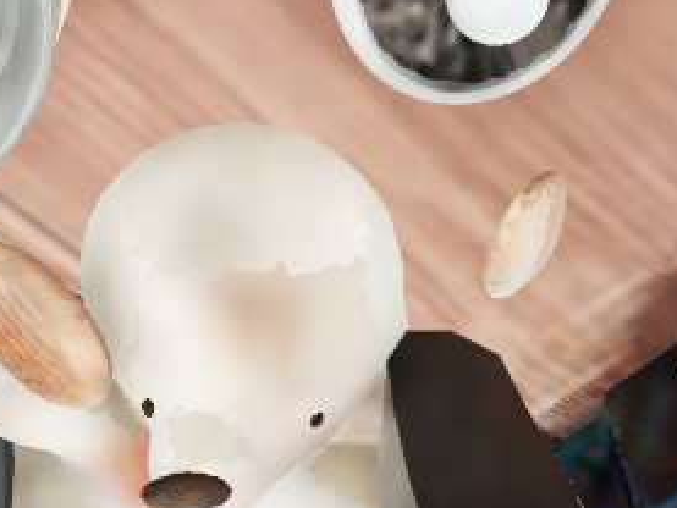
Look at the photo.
The distance from the camera to the toy dog near (243,299) is 11.8 cm.
Between the point at (372,111) and the point at (15,406), the nearer to the camera turns out to be the point at (15,406).
Seen from the camera, of the point at (394,101) and the point at (116,431) the further one is the point at (394,101).
Along the camera's viewing axis, the point at (169,20) is 20.7 cm out.
The point at (644,238) has a depth from the camera of 24.1 cm.
The distance separating the point at (524,181) and the toy dog near (243,299) is roughly 12.4 cm.
